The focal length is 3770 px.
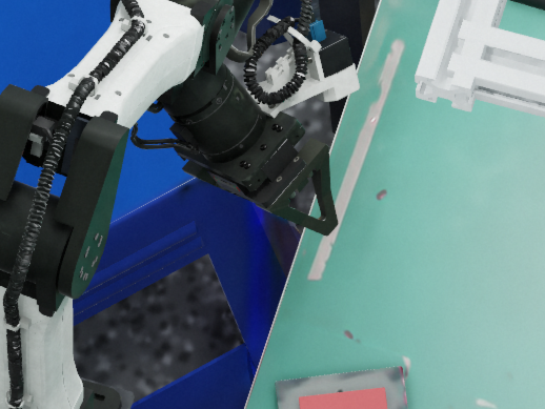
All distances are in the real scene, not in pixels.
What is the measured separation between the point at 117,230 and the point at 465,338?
480 millimetres

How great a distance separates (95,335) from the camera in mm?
3939

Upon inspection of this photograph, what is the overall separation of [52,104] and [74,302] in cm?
83.1

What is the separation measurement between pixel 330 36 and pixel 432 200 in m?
0.185

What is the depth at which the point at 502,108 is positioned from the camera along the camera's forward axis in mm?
3037

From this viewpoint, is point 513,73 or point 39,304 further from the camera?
point 39,304

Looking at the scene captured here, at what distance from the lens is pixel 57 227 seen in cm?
257.1

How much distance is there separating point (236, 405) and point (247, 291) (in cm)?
19.7

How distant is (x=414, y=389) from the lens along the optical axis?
2.953 meters

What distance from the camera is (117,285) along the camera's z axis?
3.413 meters

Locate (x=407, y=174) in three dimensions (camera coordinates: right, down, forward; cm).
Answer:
(10.8, -2.4, 302.1)

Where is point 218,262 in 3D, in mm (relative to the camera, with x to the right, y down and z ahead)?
(-50, 53, 3477)

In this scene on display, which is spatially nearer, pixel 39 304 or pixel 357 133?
pixel 39 304

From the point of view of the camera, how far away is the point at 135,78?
2636 millimetres

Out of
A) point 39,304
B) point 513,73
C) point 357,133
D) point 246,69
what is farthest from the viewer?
point 357,133

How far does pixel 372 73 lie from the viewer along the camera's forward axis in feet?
10.023

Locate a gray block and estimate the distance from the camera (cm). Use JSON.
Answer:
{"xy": [286, 393], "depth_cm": 295.1}

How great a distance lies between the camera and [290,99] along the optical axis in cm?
287.3
